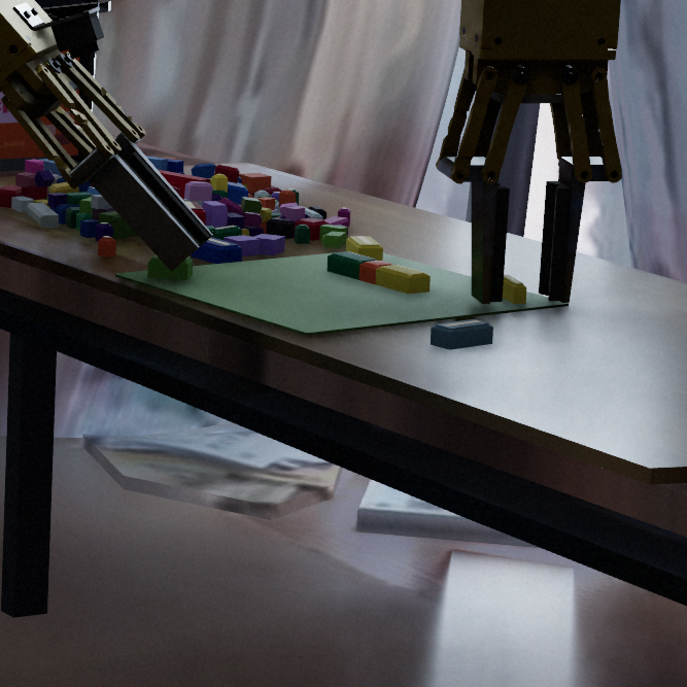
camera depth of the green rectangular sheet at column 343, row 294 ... 1.9 m
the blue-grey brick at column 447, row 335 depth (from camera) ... 1.8 m
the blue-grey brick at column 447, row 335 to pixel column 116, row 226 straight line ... 0.4 m
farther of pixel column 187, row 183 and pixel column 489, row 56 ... Pixel column 187, row 183
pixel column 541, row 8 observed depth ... 1.8 m
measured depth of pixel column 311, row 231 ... 2.1 m
